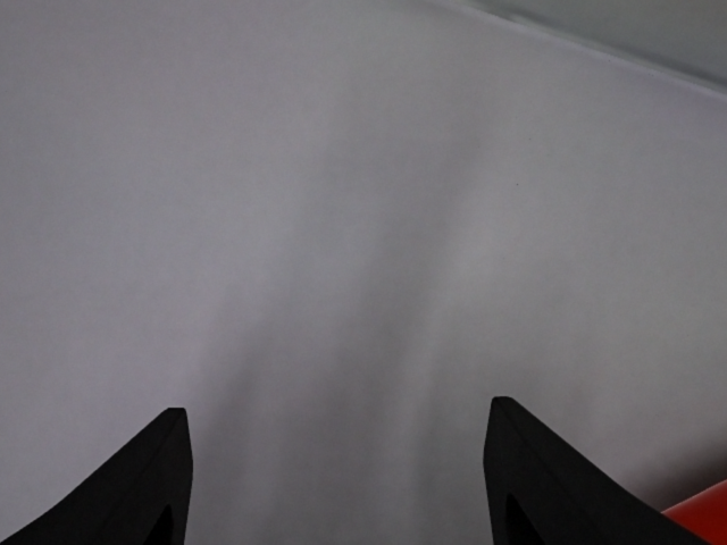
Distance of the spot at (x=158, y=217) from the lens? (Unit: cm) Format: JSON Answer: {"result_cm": 20.8}
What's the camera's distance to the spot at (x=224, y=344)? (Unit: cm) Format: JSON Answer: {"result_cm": 20.0}
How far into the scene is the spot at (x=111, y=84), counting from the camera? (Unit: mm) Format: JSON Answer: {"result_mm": 217}
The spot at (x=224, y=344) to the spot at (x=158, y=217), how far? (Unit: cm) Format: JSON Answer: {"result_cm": 4.3}
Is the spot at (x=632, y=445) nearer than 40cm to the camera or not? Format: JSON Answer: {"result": true}
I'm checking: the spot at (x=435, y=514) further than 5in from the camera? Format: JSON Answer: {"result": true}
